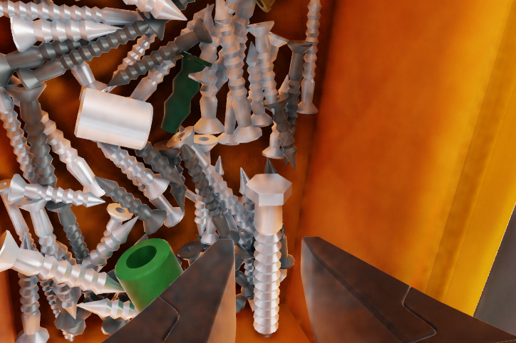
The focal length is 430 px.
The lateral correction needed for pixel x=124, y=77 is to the left.
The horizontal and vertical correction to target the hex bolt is 1 millimeter right and 9 millimeters up.
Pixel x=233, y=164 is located 30 millimeters from the end effector's fingertips.
